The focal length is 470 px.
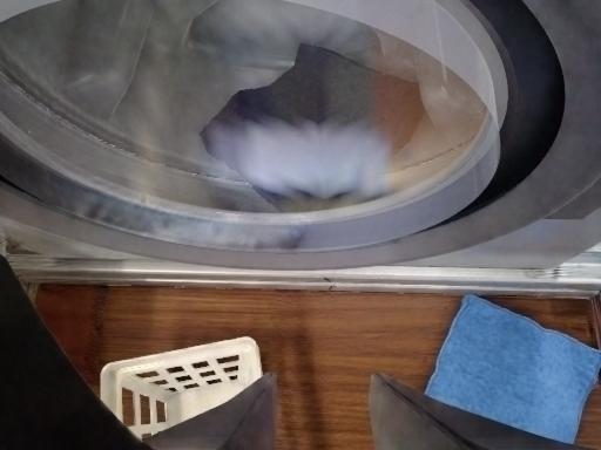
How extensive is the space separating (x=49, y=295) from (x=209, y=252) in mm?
198

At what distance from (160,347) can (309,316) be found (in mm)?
117

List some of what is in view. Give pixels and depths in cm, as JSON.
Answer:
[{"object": "white basket", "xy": [249, 367], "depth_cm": 30.8}]

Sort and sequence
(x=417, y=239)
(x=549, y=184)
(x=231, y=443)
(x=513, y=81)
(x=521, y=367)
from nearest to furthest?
(x=231, y=443), (x=513, y=81), (x=549, y=184), (x=417, y=239), (x=521, y=367)

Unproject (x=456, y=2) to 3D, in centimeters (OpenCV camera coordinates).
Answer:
(3.6, -5.1, 10.6)

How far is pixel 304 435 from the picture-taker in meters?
0.331

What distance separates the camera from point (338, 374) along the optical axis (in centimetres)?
34.4

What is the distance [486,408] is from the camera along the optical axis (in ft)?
1.069

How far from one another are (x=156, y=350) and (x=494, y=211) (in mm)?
273

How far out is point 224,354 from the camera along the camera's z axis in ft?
0.988

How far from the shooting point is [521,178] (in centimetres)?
18.4

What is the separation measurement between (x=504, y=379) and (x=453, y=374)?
0.035m

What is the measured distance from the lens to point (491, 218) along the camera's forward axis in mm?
191

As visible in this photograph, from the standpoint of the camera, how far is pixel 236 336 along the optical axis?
0.358 meters

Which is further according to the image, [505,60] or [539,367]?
[539,367]

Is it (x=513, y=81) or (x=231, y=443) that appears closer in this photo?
(x=231, y=443)

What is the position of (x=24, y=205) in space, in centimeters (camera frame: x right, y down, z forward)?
(-11.8, -0.8, 19.9)

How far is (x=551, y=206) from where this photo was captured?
0.542ft
